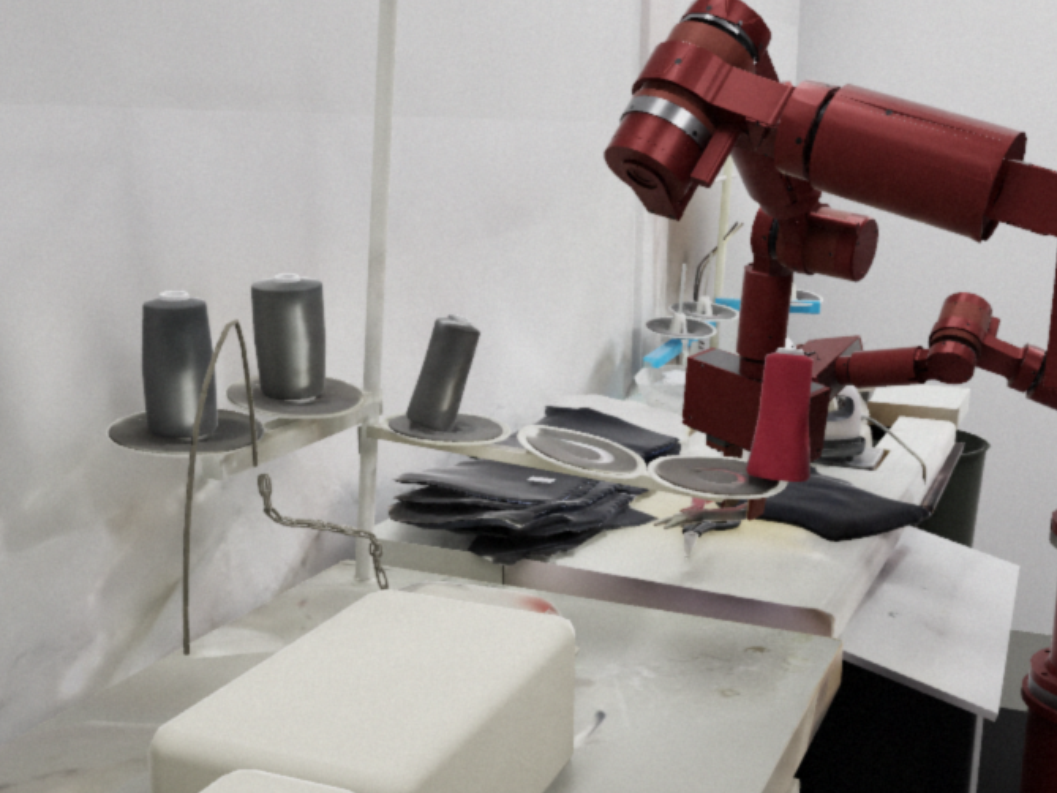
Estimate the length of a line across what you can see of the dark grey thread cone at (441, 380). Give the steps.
Real size ≈ 10.8 cm
Opposite edges: (427, 428), (462, 316)
Size in the image = √((462 - 427)² + (428 - 316)²) = 117 px
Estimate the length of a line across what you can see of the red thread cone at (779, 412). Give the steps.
Real size ≈ 11.3 cm
Opposite edges: (777, 480), (781, 347)
Size in the image = √((781 - 777)² + (480 - 347)²) = 133 px
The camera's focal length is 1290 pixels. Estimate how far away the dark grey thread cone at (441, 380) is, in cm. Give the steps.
Distance = focal length · real size / size in the image = 1290 · 10.8 / 117 = 119.1 cm
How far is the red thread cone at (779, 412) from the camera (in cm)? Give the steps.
Distance = focal length · real size / size in the image = 1290 · 11.3 / 133 = 109.6 cm
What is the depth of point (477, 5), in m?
1.627
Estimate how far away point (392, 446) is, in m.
1.542
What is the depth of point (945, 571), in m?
1.607
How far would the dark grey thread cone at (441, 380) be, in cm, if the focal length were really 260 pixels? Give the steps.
Distance = focal length · real size / size in the image = 260 · 10.8 / 117 = 24.0 cm
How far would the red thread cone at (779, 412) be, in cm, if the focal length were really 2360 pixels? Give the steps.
Distance = focal length · real size / size in the image = 2360 · 11.3 / 133 = 200.5 cm
